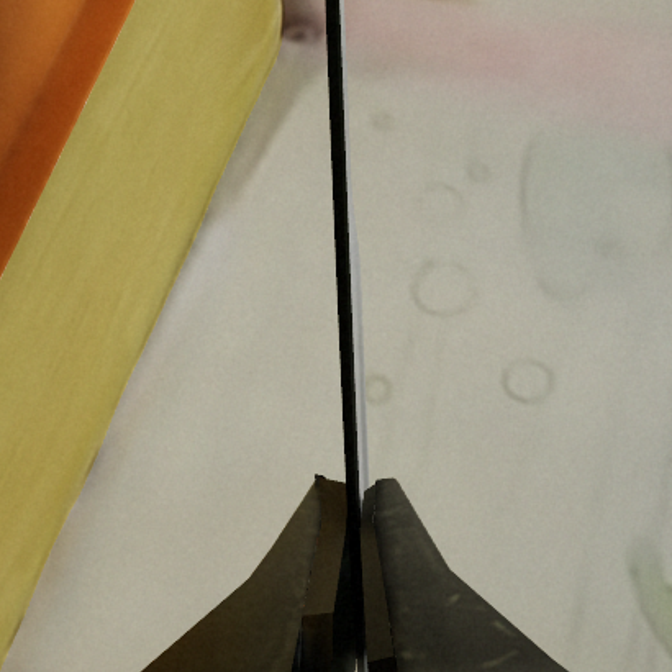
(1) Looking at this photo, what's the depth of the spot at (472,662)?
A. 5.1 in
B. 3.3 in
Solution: B. 3.3 in
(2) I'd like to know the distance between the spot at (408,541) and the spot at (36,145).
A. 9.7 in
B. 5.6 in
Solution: A. 9.7 in
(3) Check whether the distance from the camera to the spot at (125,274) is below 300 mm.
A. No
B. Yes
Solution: A. No
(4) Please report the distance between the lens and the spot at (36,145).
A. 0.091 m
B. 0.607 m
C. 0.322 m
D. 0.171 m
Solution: C. 0.322 m
